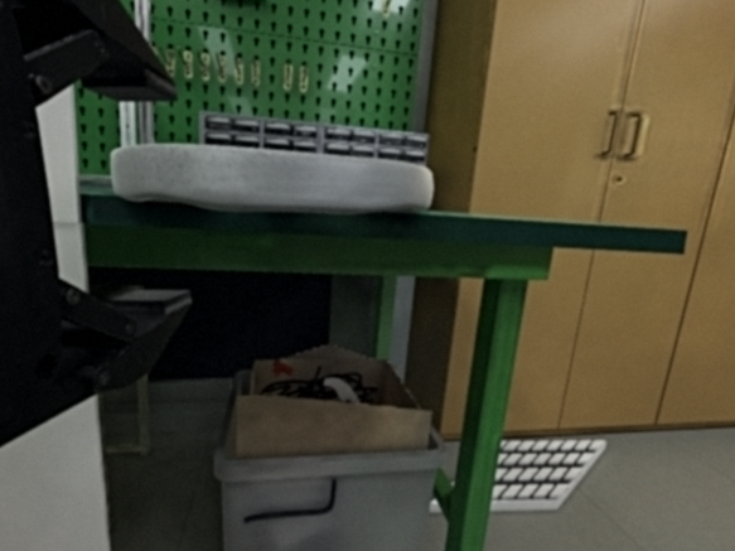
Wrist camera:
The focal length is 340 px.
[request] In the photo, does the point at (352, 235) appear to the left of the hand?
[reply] no
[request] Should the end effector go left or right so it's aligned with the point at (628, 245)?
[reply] right
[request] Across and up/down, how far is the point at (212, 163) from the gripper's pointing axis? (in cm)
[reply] left 0.3 centimeters / up 2.3 centimeters
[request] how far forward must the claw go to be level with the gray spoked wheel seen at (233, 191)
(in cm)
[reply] ~5.4 centimeters
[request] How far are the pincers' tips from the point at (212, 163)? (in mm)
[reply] ~57 millimeters
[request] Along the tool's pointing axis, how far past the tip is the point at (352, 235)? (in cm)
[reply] ~17.0 centimeters
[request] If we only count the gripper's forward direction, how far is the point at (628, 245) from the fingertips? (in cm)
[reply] ~24.4 centimeters
